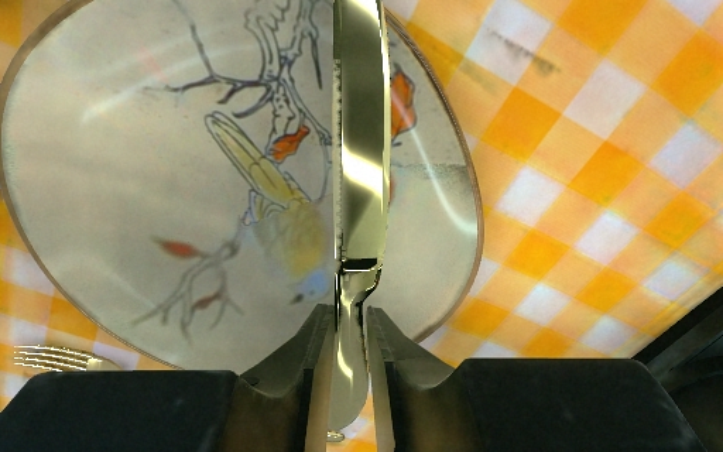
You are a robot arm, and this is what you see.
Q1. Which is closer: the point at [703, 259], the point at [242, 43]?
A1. the point at [242, 43]

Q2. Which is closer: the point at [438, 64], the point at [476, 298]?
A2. the point at [438, 64]

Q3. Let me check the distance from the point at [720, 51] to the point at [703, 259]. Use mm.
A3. 108 mm

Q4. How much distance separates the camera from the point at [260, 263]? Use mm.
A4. 180 mm

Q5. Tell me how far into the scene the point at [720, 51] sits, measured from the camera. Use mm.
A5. 144 mm

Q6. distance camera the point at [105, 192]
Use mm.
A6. 156 mm

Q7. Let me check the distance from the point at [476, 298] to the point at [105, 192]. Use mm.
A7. 194 mm

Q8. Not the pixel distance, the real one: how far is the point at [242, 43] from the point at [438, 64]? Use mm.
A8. 76 mm

